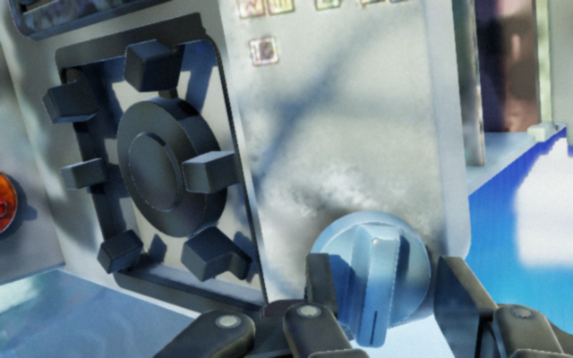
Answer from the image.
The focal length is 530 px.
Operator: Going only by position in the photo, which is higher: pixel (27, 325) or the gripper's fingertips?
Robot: the gripper's fingertips
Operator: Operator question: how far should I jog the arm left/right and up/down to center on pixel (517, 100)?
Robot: 6.0 in to the right, 1.1 in up
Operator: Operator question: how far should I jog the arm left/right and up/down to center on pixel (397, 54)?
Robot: 0.2 in to the right, 2.7 in up
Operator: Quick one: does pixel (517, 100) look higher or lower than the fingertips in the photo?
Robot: higher
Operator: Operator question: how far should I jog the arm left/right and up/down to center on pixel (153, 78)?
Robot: 3.0 in to the left, 2.4 in up
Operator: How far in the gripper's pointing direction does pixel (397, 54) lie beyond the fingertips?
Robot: 0.5 in
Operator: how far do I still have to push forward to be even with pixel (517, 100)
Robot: 10.6 in
